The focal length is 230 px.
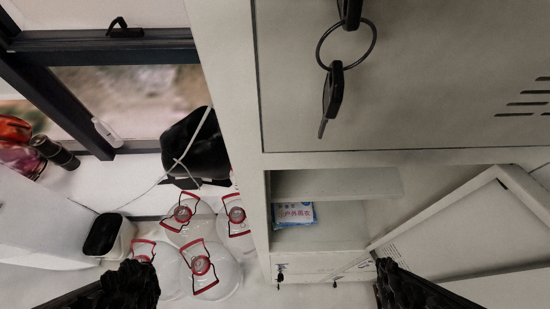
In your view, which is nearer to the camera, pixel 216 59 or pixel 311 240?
pixel 216 59

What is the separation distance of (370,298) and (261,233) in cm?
129.7

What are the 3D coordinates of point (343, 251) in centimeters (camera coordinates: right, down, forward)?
(17.5, 24.8, 60.1)

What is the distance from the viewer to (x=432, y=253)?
40.2 cm

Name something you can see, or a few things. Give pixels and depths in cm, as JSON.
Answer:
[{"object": "locker", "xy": [280, 268], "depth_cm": 81.5}, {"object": "black flask", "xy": [55, 152], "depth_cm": 123.1}, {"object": "water jug", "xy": [217, 282], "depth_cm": 95.7}, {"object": "translucent bottle", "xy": [111, 138], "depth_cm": 131.7}, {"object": "rounded box", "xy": [108, 227], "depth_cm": 151.8}]

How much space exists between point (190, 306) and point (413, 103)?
1596 millimetres

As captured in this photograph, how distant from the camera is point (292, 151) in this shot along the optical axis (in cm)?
21.1

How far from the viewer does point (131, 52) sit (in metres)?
0.877

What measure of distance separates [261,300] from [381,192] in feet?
4.028

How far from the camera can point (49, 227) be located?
44.89 inches

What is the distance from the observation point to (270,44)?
0.123 metres

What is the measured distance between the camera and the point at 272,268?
0.817 m

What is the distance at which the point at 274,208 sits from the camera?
2.048 feet

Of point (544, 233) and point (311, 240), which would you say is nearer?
point (544, 233)

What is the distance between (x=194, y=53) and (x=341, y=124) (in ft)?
2.857

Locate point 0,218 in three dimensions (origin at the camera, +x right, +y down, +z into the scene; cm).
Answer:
(-109.1, 25.3, 93.2)

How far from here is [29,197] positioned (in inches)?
41.47

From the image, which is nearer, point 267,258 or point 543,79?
point 543,79
